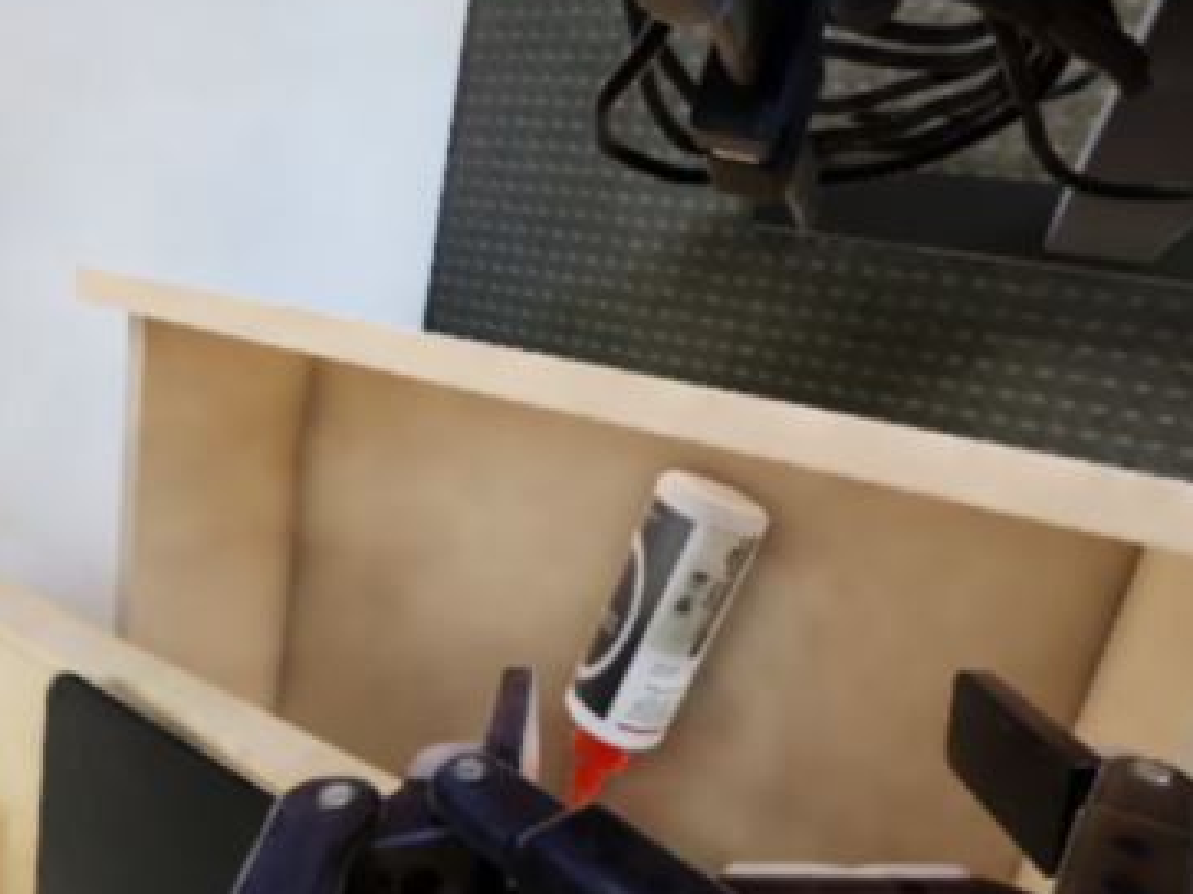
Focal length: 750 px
The longest visible dimension of the white glue bottle at pixel (x=632, y=685) is 10.4 centimeters.
Edge to edge, the white glue bottle at pixel (x=632, y=685) spans 4.0 centimeters.
